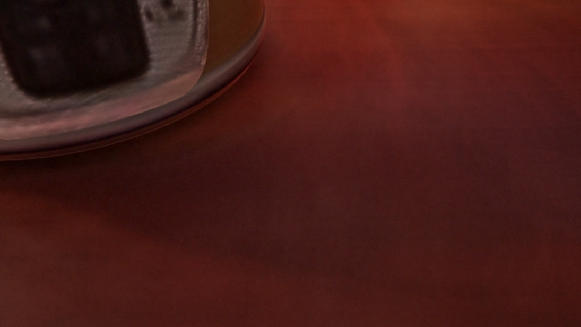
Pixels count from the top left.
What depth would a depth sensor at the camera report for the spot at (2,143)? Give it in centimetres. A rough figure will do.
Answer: 25
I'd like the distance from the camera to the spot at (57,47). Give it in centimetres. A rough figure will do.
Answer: 21
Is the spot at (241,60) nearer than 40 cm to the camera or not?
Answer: yep
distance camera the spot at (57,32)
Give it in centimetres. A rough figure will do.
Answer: 20
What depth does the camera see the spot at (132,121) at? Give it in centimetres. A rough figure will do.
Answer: 26
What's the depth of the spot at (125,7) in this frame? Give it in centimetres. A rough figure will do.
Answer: 21
